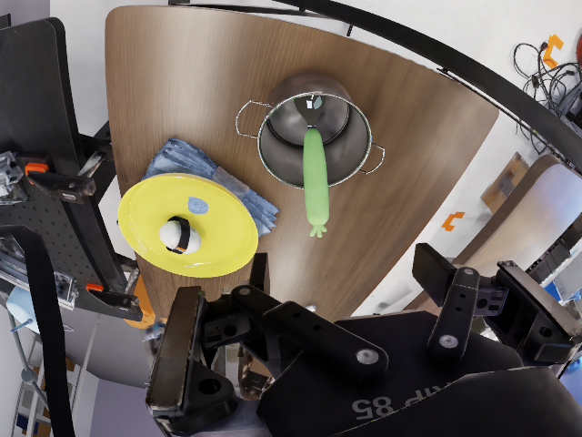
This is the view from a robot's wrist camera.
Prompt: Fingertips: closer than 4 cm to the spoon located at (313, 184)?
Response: nope

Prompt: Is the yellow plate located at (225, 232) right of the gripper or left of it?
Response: left

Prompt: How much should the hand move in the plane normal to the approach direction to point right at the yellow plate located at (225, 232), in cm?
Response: left by 10.9 cm and down by 5.8 cm

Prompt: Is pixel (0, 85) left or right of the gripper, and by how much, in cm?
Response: left by 35.0 cm

